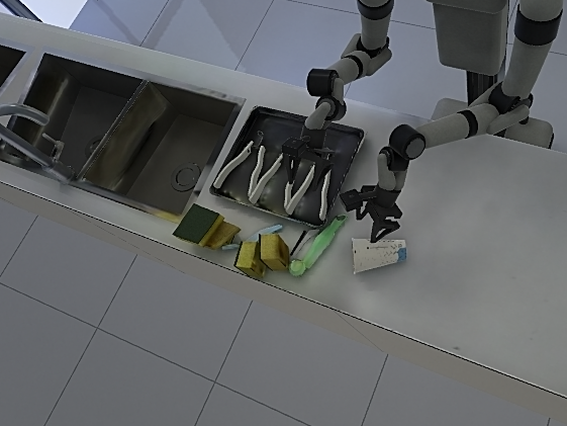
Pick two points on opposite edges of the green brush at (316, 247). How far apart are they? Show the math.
Actual size ≈ 20.7 cm
Edge pixels: (292, 274), (347, 216)
Size in the image = √((347 - 292)² + (274 - 216)²) = 80 px
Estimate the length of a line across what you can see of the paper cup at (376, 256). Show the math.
Actual size ≈ 13.2 cm
Edge pixels: (352, 256), (406, 256)
Size in the image = 406 - 352 = 54 px
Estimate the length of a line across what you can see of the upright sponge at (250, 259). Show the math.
Actual size ≈ 9.5 cm
Edge pixels: (248, 275), (254, 240)
Size in the image = √((254 - 248)² + (275 - 240)²) = 36 px
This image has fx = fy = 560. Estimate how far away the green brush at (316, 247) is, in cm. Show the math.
Depth = focal length · actual size / size in the image = 560 · 20.7 / 80 = 144.9 cm
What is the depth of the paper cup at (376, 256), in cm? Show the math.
Depth = focal length · actual size / size in the image = 560 · 13.2 / 54 = 136.9 cm
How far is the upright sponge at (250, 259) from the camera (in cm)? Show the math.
Depth = focal length · actual size / size in the image = 560 · 9.5 / 36 = 147.8 cm
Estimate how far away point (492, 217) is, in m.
1.416
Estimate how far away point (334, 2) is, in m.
2.854
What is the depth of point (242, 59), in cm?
281.8
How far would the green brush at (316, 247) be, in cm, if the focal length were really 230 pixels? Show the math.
Depth = focal length · actual size / size in the image = 230 · 20.7 / 80 = 59.5 cm
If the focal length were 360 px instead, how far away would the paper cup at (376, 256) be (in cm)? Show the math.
Depth = focal length · actual size / size in the image = 360 · 13.2 / 54 = 88.0 cm
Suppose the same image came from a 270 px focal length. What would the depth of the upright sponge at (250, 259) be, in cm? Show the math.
Depth = focal length · actual size / size in the image = 270 · 9.5 / 36 = 71.2 cm
